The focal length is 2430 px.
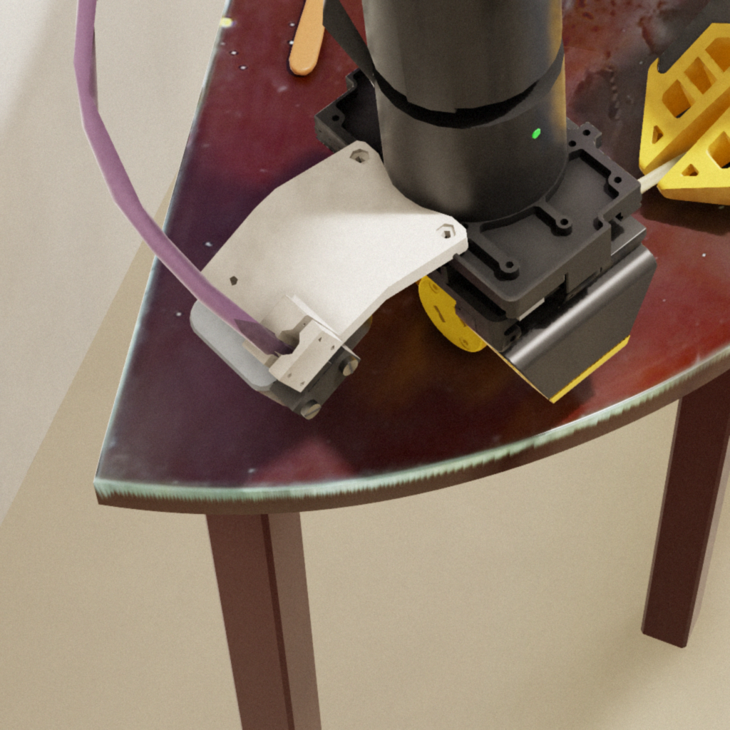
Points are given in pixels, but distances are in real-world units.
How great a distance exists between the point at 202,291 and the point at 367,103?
11.4 cm

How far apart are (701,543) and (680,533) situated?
0.012m

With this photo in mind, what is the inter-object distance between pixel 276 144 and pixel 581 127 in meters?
0.161

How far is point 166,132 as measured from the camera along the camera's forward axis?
1.557m

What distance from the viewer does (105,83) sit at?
142.1 cm

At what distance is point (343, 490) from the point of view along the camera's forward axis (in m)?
0.812

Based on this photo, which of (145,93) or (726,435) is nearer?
(726,435)

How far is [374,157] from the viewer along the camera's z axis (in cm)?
75.0

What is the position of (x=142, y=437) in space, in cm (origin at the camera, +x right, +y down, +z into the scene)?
(-7.5, 2.4, 81.9)

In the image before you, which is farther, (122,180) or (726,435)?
(726,435)

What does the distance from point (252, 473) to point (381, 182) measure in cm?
12.1

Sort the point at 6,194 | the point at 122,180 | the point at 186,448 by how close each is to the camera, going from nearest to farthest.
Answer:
the point at 122,180 < the point at 186,448 < the point at 6,194

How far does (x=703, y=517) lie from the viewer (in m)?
1.275

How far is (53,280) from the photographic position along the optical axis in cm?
143.1

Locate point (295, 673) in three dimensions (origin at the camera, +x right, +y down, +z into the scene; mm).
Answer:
(-30, 131, 1035)

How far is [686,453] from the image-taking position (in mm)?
1229

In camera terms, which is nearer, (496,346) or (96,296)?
(496,346)

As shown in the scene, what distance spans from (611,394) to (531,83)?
161mm

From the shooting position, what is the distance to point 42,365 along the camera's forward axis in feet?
4.776

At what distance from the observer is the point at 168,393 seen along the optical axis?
0.828 metres

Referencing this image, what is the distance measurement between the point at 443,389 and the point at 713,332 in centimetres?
9.6

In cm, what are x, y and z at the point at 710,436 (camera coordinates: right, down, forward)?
(17.2, 3.6, 120.7)

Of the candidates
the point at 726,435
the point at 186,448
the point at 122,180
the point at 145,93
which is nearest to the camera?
the point at 122,180
